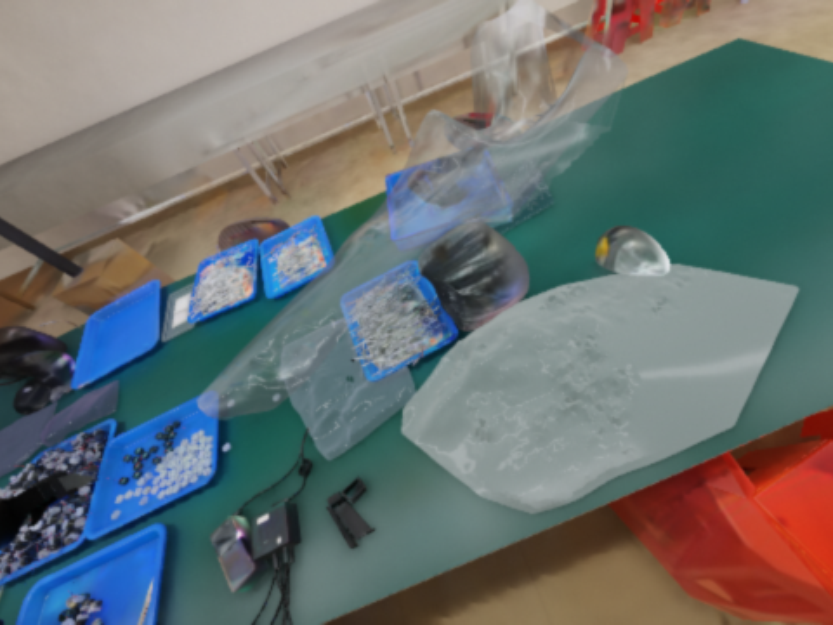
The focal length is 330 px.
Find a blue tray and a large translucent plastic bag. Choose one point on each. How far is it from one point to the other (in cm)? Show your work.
Blue tray: at (132, 441), depth ≈ 92.4 cm
Large translucent plastic bag: at (523, 403), depth ≈ 69.1 cm
Offset in the image plane ≈ 103.6 cm
Depth offset = 92.4 - 69.1 = 23.3 cm
Distance = √(offset in the image plane² + depth offset²) = √(103.6² + 23.3²) = 106.2 cm
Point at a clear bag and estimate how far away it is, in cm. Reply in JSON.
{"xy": [427, 200], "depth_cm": 84.1}
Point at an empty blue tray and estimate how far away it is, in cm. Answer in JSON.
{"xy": [141, 309], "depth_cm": 128.1}
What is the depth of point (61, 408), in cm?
108.1
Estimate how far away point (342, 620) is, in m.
1.20
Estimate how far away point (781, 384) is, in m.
0.63
